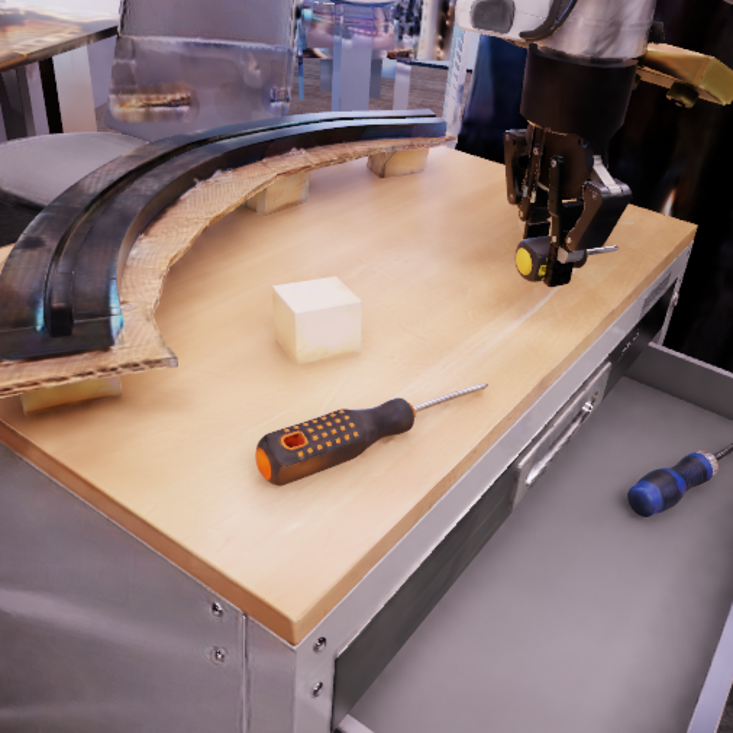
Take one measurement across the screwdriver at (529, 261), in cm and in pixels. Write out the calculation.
Physical span ≈ 3.5 cm
Edge pixels: (526, 279), (535, 237)
Apparent span = √((535 − 526)² + (279 − 237)²) = 43 px
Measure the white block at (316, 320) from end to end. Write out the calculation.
Physical span ≈ 6.9 cm
Edge pixels: (273, 327), (360, 313)
Apparent span = √((360 − 273)² + (327 − 313)²) = 88 px
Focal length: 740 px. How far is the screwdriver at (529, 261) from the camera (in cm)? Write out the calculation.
Depth = focal length × physical span ÷ apparent span = 740 × 3.5 ÷ 43 = 60.2 cm
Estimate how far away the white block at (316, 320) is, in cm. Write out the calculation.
Depth = focal length × physical span ÷ apparent span = 740 × 6.9 ÷ 88 = 58.0 cm
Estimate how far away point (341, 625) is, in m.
0.407
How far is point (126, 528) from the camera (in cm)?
41.9
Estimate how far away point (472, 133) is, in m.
1.434
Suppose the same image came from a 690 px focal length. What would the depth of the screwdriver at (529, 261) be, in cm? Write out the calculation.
Depth = focal length × physical span ÷ apparent span = 690 × 3.5 ÷ 43 = 56.2 cm
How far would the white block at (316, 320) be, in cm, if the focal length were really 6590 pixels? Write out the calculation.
Depth = focal length × physical span ÷ apparent span = 6590 × 6.9 ÷ 88 = 516.7 cm
